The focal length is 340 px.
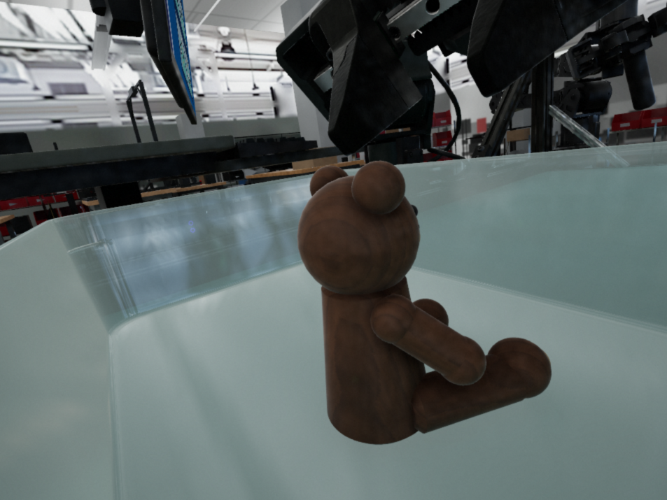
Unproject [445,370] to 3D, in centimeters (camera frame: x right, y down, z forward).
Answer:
(2.7, 2.9, 8.1)

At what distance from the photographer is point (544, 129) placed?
0.581 meters

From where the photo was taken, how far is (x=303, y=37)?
0.189 m

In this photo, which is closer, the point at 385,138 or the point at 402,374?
the point at 402,374

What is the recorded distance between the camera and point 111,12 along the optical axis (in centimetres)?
63.2

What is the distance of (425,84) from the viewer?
35.6 centimetres

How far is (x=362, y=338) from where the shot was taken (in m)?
0.084

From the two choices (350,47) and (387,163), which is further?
(350,47)

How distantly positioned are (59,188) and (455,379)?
63.4cm

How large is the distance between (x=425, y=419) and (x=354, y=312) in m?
0.033

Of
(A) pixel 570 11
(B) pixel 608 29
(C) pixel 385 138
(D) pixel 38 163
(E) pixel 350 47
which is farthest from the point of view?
(B) pixel 608 29

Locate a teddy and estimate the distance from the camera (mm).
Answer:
(379, 393), 86 mm

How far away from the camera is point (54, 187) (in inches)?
20.21

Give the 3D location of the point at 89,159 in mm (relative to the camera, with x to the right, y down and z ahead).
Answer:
(-362, -133, 506)

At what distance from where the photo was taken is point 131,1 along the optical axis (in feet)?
2.128

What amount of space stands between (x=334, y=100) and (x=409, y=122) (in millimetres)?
288

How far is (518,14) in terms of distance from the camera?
8.2 centimetres

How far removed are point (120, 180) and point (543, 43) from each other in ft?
2.058
